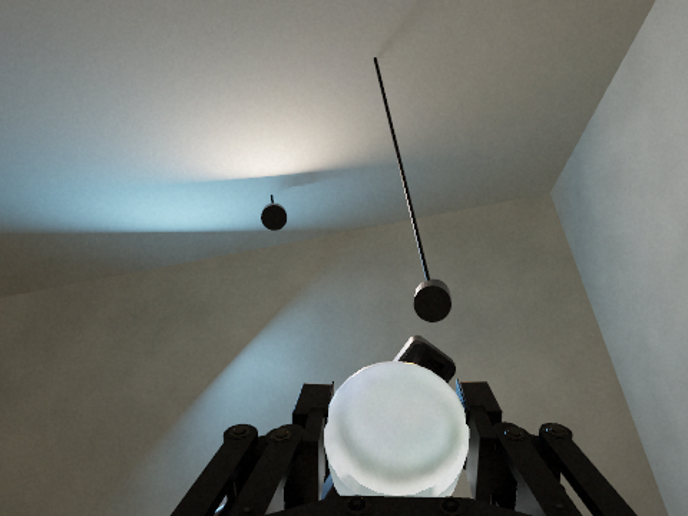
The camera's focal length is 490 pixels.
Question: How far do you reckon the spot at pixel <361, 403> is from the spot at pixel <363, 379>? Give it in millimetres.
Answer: 7 millimetres.

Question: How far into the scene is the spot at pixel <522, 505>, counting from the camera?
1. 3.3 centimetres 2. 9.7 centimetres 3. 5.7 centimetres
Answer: 2.

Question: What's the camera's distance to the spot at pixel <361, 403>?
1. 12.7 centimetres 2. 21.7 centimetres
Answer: 1.

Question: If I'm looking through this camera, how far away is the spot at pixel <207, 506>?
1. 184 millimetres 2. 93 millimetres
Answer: 2.

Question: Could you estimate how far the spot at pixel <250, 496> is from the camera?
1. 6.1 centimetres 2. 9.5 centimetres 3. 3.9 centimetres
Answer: 2.

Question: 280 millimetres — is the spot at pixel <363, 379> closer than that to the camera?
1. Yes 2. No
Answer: 1.

